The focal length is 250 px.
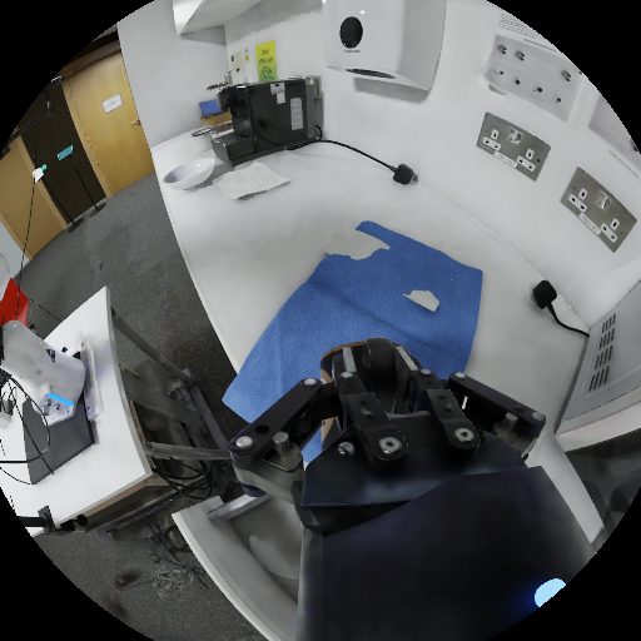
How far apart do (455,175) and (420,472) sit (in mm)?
608

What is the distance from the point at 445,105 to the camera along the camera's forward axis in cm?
34.5

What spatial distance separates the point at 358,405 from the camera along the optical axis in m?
0.090

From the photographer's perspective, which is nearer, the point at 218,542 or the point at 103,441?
the point at 218,542

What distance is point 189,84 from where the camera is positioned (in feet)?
2.658

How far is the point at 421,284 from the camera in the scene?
1.139ft

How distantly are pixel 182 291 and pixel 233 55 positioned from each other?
5.083 feet

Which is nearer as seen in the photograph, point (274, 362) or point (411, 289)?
point (274, 362)

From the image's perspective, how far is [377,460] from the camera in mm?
62

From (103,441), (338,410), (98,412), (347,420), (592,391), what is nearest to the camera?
(347,420)

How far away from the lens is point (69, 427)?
0.327 meters

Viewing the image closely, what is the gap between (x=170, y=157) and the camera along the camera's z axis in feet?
2.549

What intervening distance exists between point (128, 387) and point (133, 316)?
1.216 m

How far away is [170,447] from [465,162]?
3.185 ft

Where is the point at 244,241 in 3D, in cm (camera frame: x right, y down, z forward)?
(-13.6, -14.3, 41.7)

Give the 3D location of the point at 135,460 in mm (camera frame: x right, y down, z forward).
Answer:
(-357, 270, 334)

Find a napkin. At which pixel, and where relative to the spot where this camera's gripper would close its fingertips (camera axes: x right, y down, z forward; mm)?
(238,178), offset (-249, -398, 385)

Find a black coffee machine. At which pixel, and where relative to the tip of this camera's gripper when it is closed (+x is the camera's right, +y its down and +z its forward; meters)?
[277, 114], offset (-0.163, -0.638, 0.385)

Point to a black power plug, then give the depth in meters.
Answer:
(538,296), 0.318 meters

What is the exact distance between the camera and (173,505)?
0.826 metres
